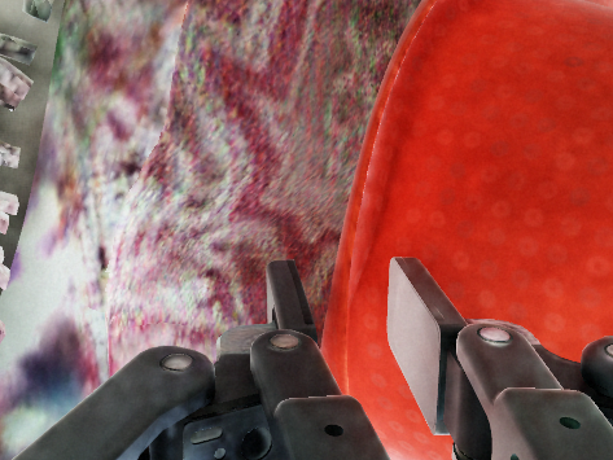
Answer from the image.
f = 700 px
Question: I'm aiming for the spot at (490, 197): left or right from here?
Answer: It's right for the spot at (490, 197).

Question: distance camera the spot at (486, 154)
Answer: It's about 17.1 cm away.

Question: The spot at (316, 172) — how much sideways and how much up or down to line up?
Answer: 0.0 cm to the left and 2.0 cm up, roughly.

Question: Distance the end effector must still advance to draw even with the spot at (316, 172)?
Answer: 3.9 cm or so.

Question: Which direction and how far sideways to align the fingertips with the spot at (486, 154)?
Answer: It's 3.7 cm to the right.

Question: In the wrist-mounted camera's frame, is an up or a down shift needed to point at the spot at (490, 197)?
Answer: Move up in the image.

